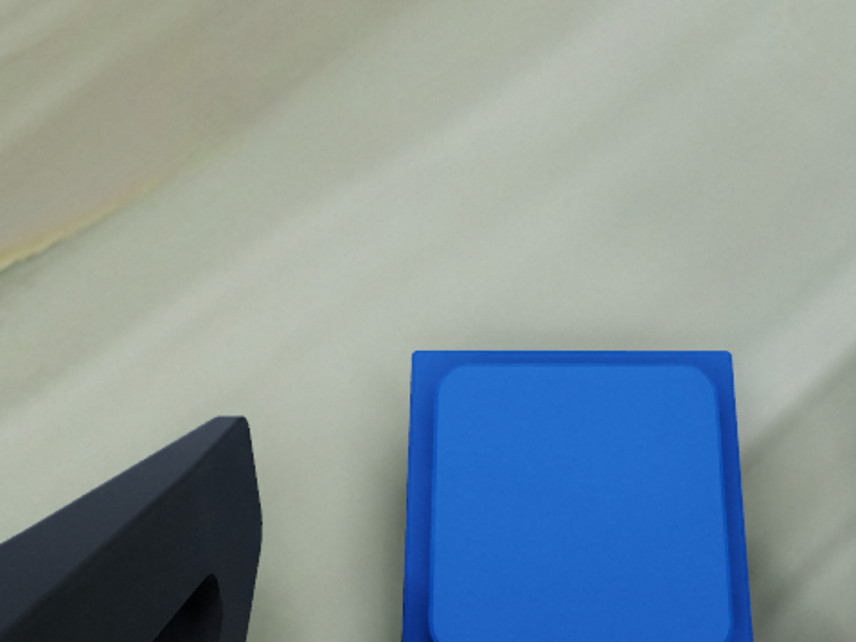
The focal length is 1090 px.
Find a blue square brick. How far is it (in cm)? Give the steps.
Pixel: (614, 455)
Edge pixels: (406, 522), (744, 522)
Size in pixels = 744 - 406 = 338 px
Actual size ≈ 3.2 cm
Depth = focal length · actual size / size in pixels = 1090 · 3.2 / 338 = 10.3 cm
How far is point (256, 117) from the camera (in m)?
0.160
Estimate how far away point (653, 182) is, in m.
0.157
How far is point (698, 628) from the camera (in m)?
0.094
